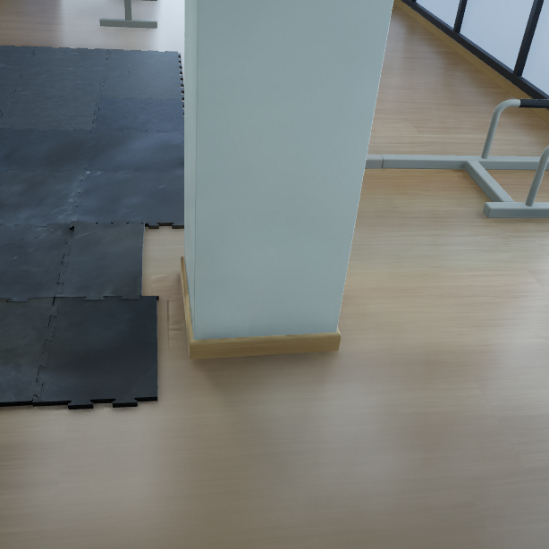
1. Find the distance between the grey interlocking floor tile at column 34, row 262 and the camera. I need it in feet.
7.6
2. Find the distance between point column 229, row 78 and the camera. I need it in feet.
5.0
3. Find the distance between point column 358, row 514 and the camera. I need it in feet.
5.2
